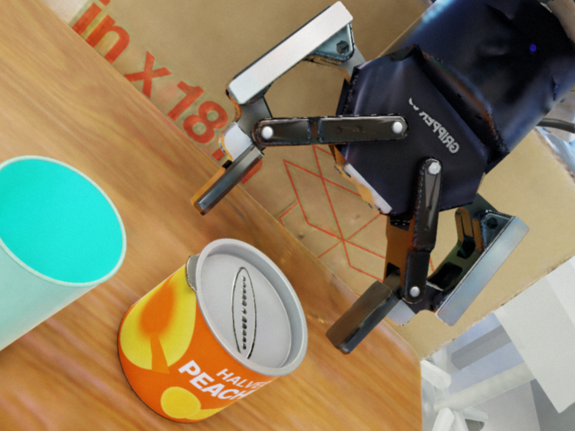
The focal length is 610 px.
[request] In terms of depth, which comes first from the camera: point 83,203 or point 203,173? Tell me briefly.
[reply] Point 83,203.
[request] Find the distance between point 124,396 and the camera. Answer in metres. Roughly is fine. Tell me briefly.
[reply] 0.26 m.
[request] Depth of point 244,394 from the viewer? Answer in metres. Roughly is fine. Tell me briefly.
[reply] Approximately 0.26 m.
